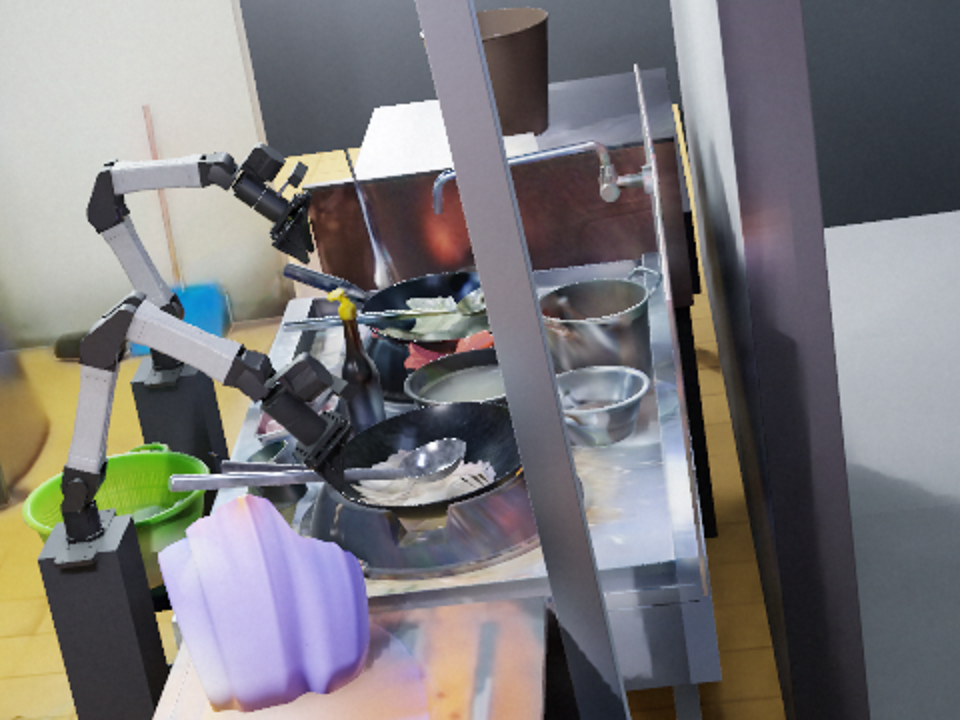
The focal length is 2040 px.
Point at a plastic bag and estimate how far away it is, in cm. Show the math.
Position in the image: (243, 559)
Edges: (240, 496), (298, 697)
Size in the image = √((298 − 240)² + (697 − 496)²) = 209 px
True size ≈ 28.9 cm
Depth = focal length × true size ÷ size in the image = 2040 × 28.9 ÷ 209 = 282.1 cm
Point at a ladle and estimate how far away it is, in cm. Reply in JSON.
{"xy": [471, 305], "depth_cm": 428.0}
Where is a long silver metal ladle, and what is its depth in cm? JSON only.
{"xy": [423, 467], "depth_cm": 358.4}
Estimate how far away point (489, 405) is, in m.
3.693
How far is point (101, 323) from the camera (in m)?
3.374
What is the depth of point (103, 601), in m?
3.524
